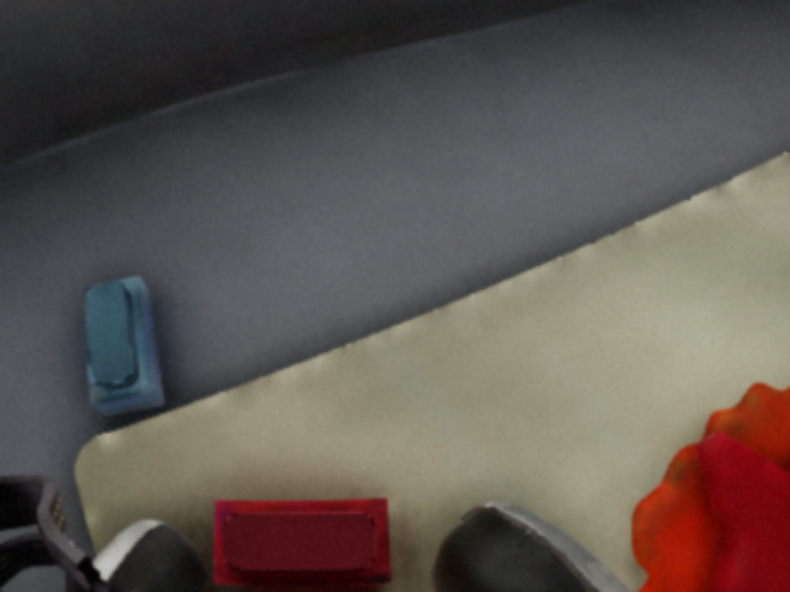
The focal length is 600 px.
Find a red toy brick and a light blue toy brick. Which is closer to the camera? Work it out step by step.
Red toy brick: at (262, 529), depth ~ 9.6 cm
Light blue toy brick: at (114, 325), depth ~ 13.6 cm
Depths: 9.6 < 13.6
Closer to the camera: red toy brick
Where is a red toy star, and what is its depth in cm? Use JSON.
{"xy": [769, 590], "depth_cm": 9.0}
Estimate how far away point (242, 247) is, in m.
0.16
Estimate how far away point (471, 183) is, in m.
0.17
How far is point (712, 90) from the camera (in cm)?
19.0
